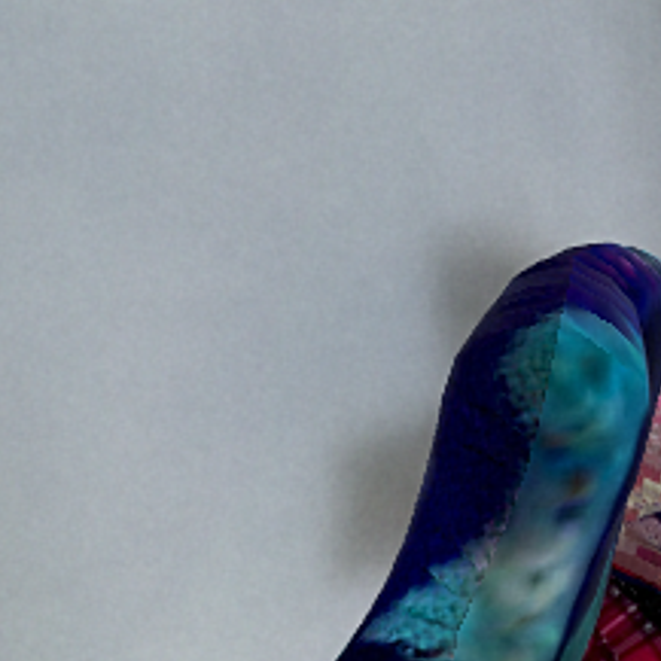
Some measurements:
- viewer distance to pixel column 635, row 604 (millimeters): 276
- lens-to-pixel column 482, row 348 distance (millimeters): 88
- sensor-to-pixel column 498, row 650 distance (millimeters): 81
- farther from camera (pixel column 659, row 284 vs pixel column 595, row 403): pixel column 659, row 284
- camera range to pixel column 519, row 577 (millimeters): 83
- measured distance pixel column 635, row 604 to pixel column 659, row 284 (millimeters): 252
